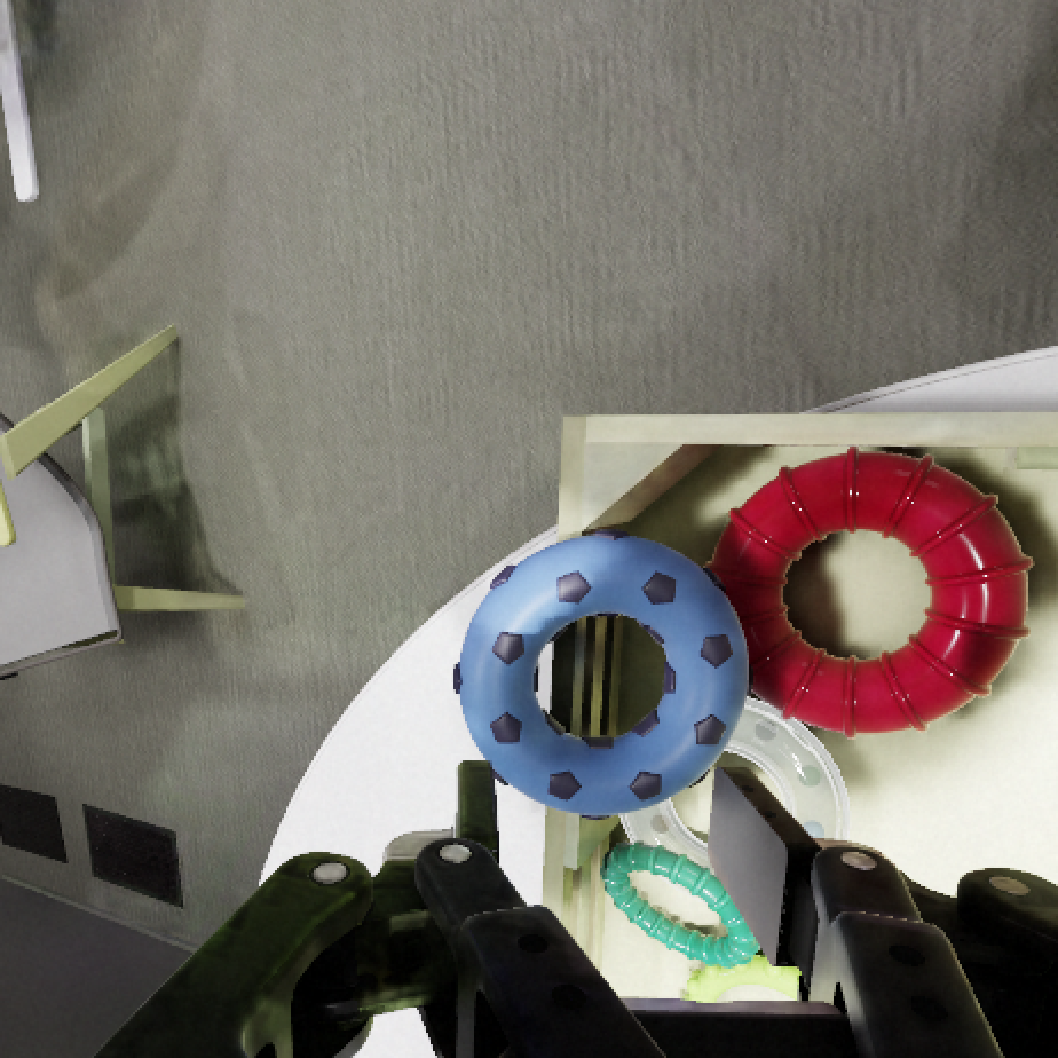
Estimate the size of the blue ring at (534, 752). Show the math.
True span ≈ 9.3 cm
Edge pixels: (538, 803), (666, 547)
Span in pixels = √((666 − 538)² + (803 − 547)²) = 286 px
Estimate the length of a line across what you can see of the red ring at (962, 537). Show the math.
True span ≈ 8.9 cm
Edge pixels: (826, 455), (930, 723)
Span in pixels = √((930 − 826)² + (723 − 455)²) = 287 px
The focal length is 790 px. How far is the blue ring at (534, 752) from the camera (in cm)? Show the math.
Depth = focal length × true span / span in pixels = 790 × 9.3 / 286 = 25.7 cm
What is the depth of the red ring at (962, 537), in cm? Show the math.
Depth = focal length × true span / span in pixels = 790 × 8.9 / 287 = 24.5 cm
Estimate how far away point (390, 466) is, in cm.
163.4
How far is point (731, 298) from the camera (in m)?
1.242
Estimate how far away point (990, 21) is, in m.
1.024
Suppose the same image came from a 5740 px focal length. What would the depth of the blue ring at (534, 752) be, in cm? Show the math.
Depth = focal length × true span / span in pixels = 5740 × 9.3 / 286 = 186.7 cm
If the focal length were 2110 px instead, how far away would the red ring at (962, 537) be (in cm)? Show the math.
Depth = focal length × true span / span in pixels = 2110 × 8.9 / 287 = 65.4 cm
